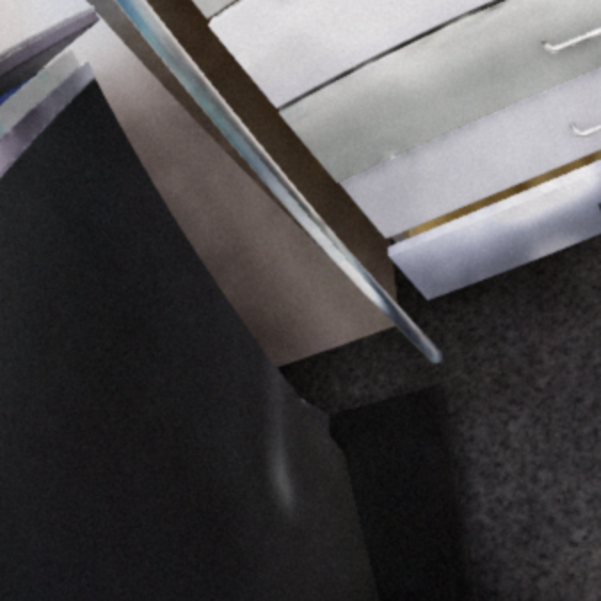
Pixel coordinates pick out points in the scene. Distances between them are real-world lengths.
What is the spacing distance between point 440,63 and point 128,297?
419mm

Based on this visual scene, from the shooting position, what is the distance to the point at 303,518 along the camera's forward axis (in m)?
0.606

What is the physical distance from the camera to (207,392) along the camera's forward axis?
48.2cm

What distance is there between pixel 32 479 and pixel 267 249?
0.639 meters

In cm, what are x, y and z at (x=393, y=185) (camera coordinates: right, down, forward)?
(13.0, -16.1, 68.9)

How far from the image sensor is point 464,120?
581 mm

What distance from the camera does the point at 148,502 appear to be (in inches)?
13.39

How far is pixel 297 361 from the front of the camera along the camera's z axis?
1.146 metres

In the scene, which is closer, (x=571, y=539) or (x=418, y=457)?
(x=571, y=539)

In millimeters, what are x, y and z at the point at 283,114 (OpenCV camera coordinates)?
(-26, -226, 596)

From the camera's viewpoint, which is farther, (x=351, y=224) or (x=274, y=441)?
(x=351, y=224)

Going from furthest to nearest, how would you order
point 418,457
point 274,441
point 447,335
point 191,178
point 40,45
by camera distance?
point 447,335 > point 418,457 > point 191,178 > point 274,441 > point 40,45

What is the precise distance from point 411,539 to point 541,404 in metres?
0.310

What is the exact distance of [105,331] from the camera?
1.147ft

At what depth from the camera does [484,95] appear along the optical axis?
548 mm

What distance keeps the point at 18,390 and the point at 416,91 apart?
0.517m

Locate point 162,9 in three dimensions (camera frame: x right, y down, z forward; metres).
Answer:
(-0.222, -0.411, 0.644)

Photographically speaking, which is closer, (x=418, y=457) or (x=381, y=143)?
(x=381, y=143)

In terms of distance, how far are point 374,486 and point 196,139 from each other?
639 mm

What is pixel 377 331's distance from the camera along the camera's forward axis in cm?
104.3

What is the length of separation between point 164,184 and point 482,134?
0.469 m

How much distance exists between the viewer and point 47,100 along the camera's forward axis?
0.315 metres

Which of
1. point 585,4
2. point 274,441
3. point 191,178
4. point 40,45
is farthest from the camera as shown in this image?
point 191,178
